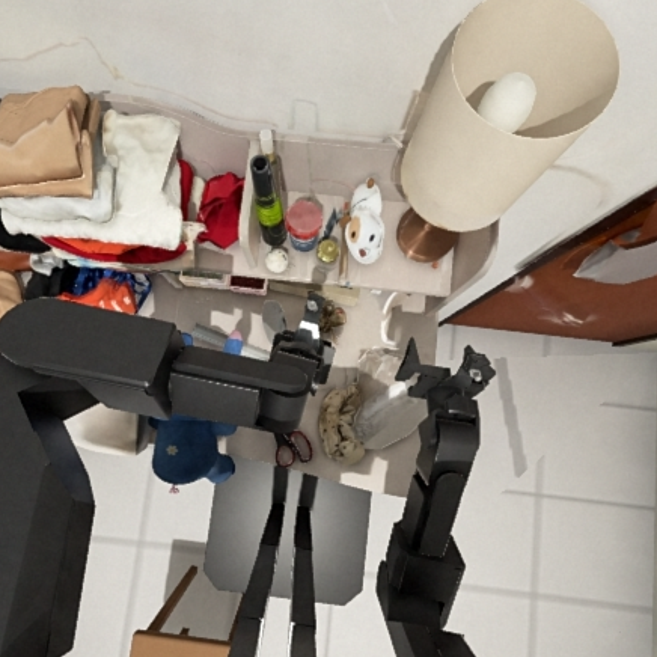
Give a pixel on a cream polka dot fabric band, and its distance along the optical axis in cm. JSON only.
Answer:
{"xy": [338, 446], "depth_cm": 63.7}

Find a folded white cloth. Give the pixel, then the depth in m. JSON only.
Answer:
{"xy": [145, 222], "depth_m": 0.504}

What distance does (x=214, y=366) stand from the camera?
1.061ft

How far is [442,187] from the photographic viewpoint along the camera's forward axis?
0.45m

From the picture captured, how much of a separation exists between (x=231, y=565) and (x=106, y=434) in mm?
818

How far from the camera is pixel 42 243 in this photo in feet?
1.89

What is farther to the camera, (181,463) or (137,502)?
(137,502)

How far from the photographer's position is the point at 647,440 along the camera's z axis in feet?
4.95

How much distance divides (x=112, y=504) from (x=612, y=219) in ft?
6.36

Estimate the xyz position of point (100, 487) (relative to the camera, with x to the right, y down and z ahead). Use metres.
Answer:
(-1.083, 0.762, 1.183)

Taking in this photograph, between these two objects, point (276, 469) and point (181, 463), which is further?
point (276, 469)

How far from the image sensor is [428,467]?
17.57 inches

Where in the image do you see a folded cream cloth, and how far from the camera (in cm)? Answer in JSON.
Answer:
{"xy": [190, 240], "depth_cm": 58.7}

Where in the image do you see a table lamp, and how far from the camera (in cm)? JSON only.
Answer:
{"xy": [498, 143], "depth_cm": 37.1}

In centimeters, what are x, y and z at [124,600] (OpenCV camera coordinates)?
(-93.6, 124.3, 105.4)

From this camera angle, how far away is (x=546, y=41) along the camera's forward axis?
0.44 m

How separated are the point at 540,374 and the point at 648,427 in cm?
54.7

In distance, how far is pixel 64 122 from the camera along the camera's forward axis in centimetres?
42.1

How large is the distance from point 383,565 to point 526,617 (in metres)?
1.36

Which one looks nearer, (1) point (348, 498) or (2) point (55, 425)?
(2) point (55, 425)

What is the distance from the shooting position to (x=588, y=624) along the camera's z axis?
1.24 m
